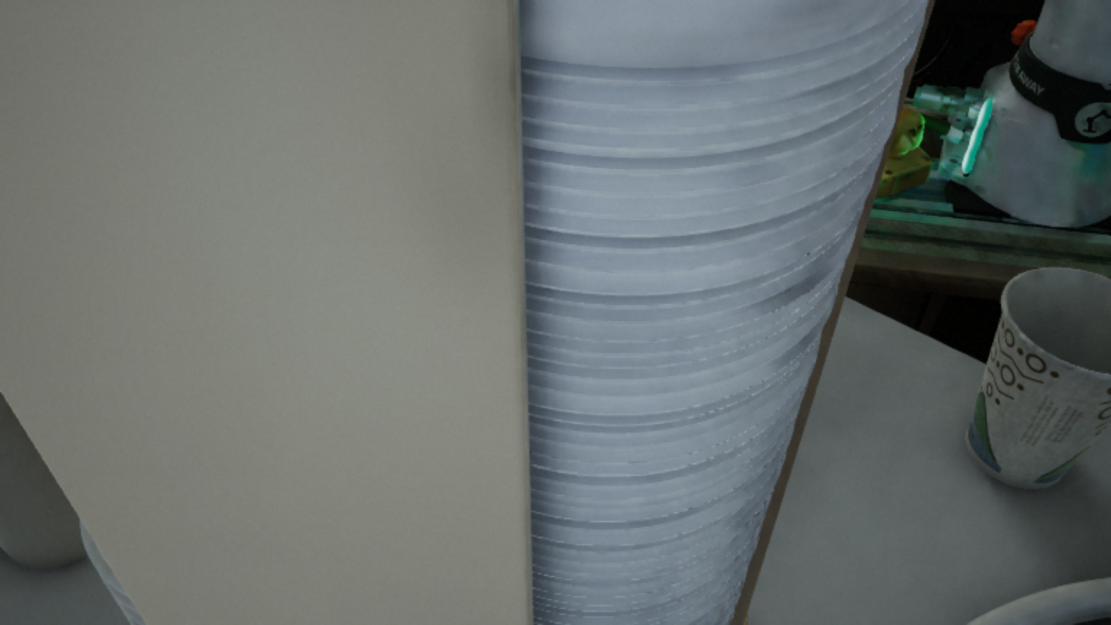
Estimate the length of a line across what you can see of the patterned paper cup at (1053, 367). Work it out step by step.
Actual size ≈ 13.4 cm
Endpoints: (1023, 487), (1079, 269)
Size in the image = √((1079 − 1023)² + (487 − 269)²) = 225 px
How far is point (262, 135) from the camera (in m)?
0.117
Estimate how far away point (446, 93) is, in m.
0.110
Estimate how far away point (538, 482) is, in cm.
17.6
